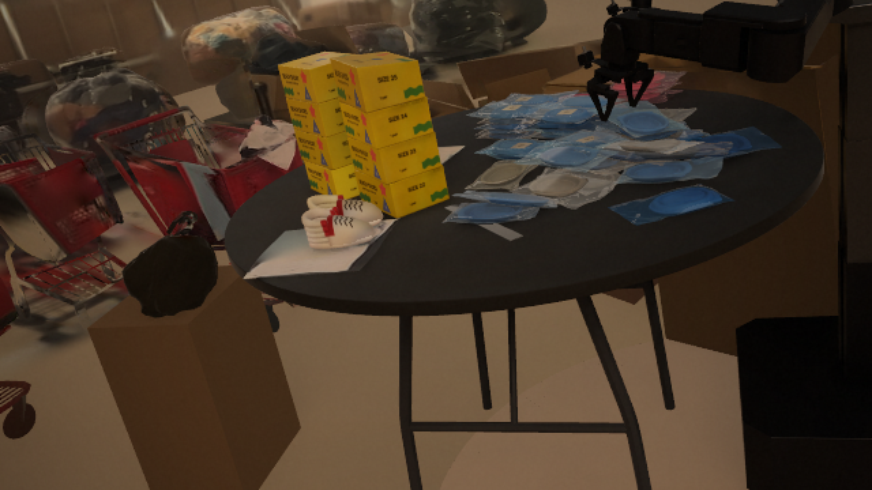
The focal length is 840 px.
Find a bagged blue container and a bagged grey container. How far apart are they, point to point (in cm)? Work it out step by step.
Bagged blue container: pixel (646, 207), depth: about 163.4 cm
Bagged grey container: pixel (511, 178), depth: about 195.0 cm
Difference across the image: about 24.8 cm
Depth difference = 195.0 - 163.4 = 31.6 cm
Straight-line distance = sqrt(difference across the image^2 + depth difference^2) = sqrt(24.8^2 + 31.6^2) = 40.2 cm
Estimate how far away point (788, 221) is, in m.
2.516
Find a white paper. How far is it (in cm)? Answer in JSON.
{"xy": [297, 252], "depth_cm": 180.3}
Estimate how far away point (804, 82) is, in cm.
232.1
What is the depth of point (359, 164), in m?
1.978
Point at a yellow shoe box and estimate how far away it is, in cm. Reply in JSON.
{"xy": [333, 146], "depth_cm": 203.3}
